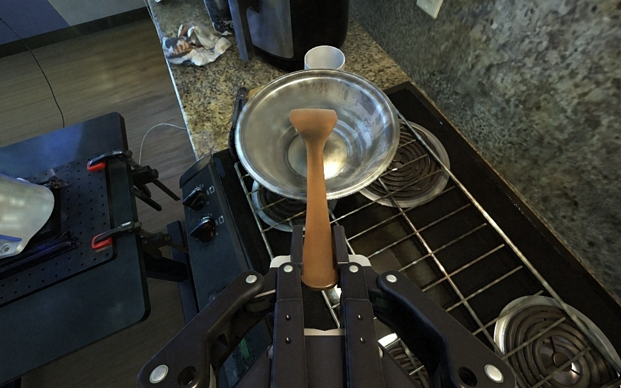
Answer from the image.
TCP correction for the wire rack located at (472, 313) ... right by 0.255 m / down by 0.242 m
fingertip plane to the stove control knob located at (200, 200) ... 0.308 m
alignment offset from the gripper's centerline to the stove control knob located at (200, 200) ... left by 0.244 m / down by 0.148 m
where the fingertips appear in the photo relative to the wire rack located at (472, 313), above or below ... above
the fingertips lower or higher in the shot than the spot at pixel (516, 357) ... higher
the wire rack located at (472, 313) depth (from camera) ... 0.381 m
